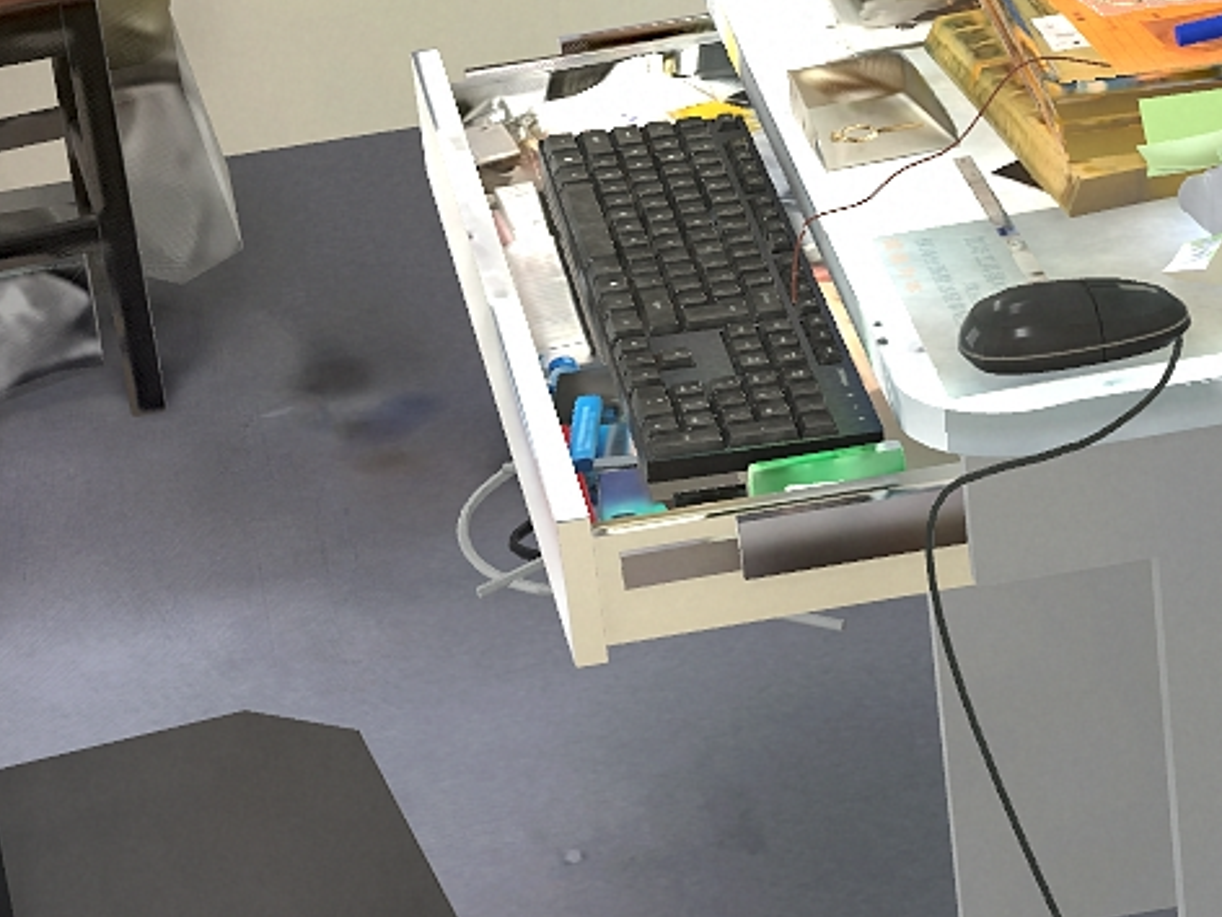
Judging from the image, the black mouse seen at (1062, 317) is about 0.11 meters long.
From the image, the width of the black mouse seen at (1062, 317) is estimated at 0.04 meters.
Along the camera's viewing axis, the black keyboard seen at (679, 286) is 2.61 meters out.
